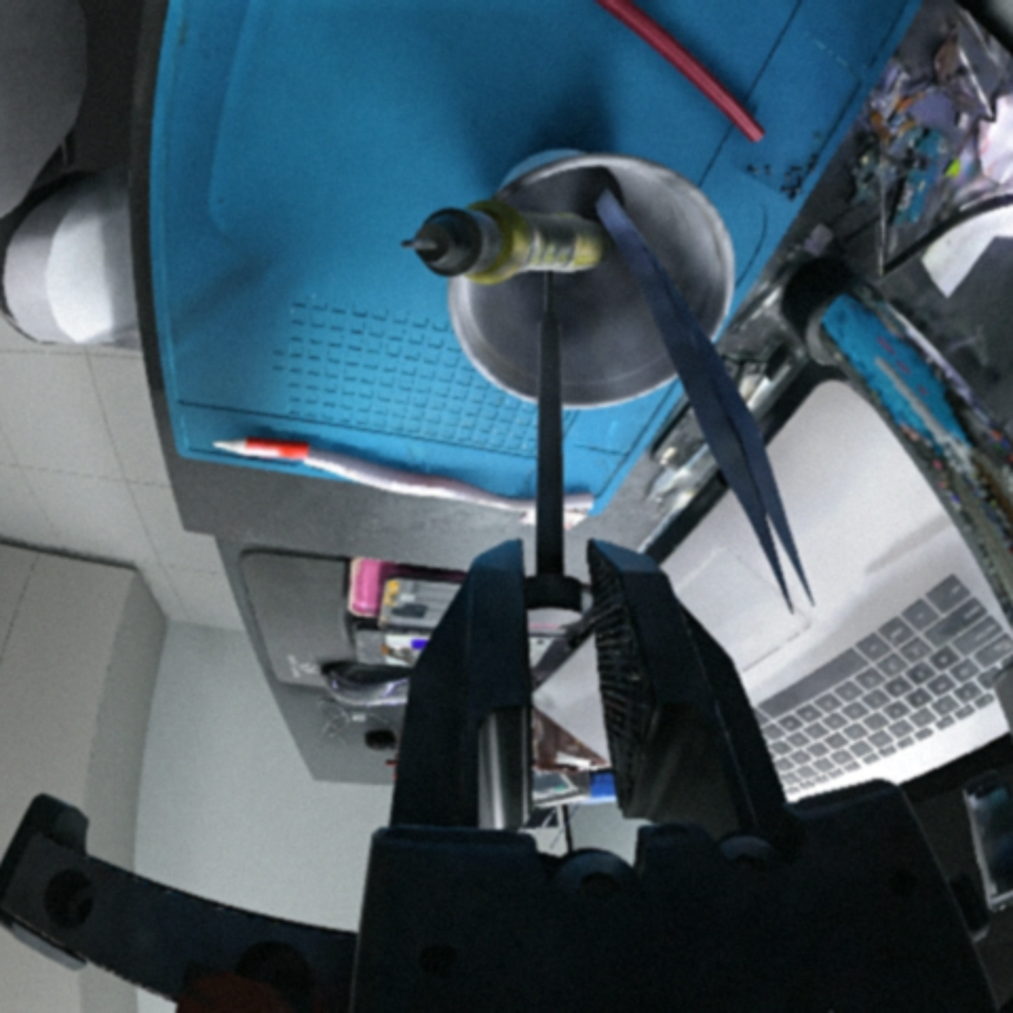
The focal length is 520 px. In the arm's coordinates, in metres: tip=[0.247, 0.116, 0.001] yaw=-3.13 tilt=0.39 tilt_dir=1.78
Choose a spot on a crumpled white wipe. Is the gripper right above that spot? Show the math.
Crumpled white wipe: pixel (999, 144)
Going straight down, the gripper lands at: (525, 398)
Error right in the picture ≈ 0.224 m
Error up in the picture ≈ 0.103 m
Picture right, in the arm's axes = (cos(yaw), sin(yaw)) = (cos(-3.13), sin(-3.13)) = (-1.000, -0.012)
Picture up, in the arm's axes = (-sin(yaw), cos(yaw)) = (0.012, -1.000)
Move = error right × picture right + error up × picture up = 0.224 × (-1.000, -0.012) + 0.103 × (0.012, -1.000) = (-0.223, -0.106) m
Goal = tip + move = (0.247, 0.116) + (-0.223, -0.106) = (0.024, 0.010) m
Length of the move = √((-0.223)² + (-0.106)²) = 0.247 m
Lined up (within 0.02 m)? 0.247 ≥ 0.02, so no
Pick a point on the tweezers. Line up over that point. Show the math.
Tweezers: pixel (729, 423)
Going straight down, the gripper lands at: (525, 398)
Error right in the picture ≈ 0.041 m
Error up in the picture ≈ 0.018 m, after correcting for the viewing angle (in raw pixels, the point is below the landing spot)
Picture right, in the arm's axes = (cos(yaw), sin(yaw)) = (cos(-3.13), sin(-3.13)) = (-1.000, -0.012)
Picture up, in the arm's axes = (-sin(yaw), cos(yaw)) = (0.012, -1.000)
Move = error right × picture right + error up × picture up = 0.041 × (-1.000, -0.012) + 0.018 × (0.012, -1.000) = (-0.041, -0.018) m
Goal = tip + move = (0.247, 0.116) + (-0.041, -0.018) = (0.206, 0.098) m
Length of the move = √((-0.041)² + (-0.018)²) = 0.045 m
Lined up to begin with (within 0.02 m)? 0.045 ≥ 0.02, so no
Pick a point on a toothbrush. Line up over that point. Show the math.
Toothbrush: pixel (281, 446)
Going straight down, the gripper lands at: (525, 398)
Error right in the picture ≈ -0.105 m
Error up in the picture ≈ -0.067 m
Picture right, in the arm's axes = (cos(yaw), sin(yaw)) = (cos(-3.13), sin(-3.13)) = (-1.000, -0.012)
Picture up, in the arm's axes = (-sin(yaw), cos(yaw)) = (0.012, -1.000)
Move = error right × picture right + error up × picture up = -0.105 × (-1.000, -0.012) + (-0.067) × (0.012, -1.000) = (0.104, 0.068) m
Goal = tip + move = (0.247, 0.116) + (0.104, 0.068) = (0.351, 0.184) m
Length of the move = √(0.104² + 0.068²) = 0.124 m
Lined up to begin with (within 0.02 m)? 0.124 ≥ 0.02, so no
